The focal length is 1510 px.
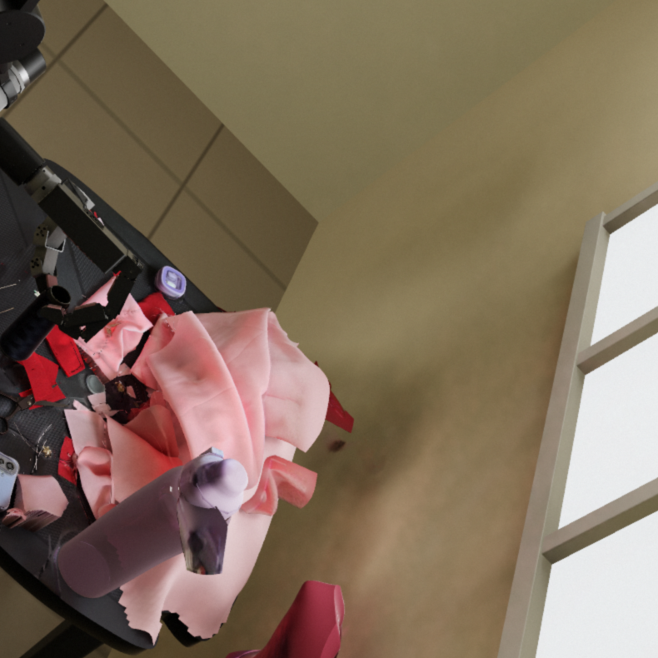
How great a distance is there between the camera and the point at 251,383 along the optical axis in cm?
233.9

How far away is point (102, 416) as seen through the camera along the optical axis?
2.289 m

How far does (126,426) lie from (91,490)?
0.452 ft

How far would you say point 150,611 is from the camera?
2.124 metres

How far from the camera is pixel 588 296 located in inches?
98.03

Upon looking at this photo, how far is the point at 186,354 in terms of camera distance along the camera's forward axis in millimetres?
2388

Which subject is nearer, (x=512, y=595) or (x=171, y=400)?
(x=512, y=595)

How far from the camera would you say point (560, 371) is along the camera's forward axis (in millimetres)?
2347

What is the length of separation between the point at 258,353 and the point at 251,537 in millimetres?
319

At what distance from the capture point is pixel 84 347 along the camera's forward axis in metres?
2.318

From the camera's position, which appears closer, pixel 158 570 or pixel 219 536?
pixel 219 536

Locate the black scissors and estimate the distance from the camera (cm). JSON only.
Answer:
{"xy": [27, 404], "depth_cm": 217.9}

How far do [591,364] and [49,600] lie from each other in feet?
2.903

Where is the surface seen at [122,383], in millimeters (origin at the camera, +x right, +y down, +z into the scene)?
(-323, 85, 2362)

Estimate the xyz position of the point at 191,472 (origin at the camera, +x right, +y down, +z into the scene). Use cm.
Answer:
(-17.8, 18.6, 195.7)

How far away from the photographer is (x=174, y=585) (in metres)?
2.157

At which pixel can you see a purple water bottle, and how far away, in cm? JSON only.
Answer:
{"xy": [145, 545], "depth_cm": 199.5}

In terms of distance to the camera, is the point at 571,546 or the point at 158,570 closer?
the point at 571,546

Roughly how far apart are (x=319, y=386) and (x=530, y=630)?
25.04 inches

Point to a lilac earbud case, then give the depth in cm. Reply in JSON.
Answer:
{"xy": [167, 281], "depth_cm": 252.8}
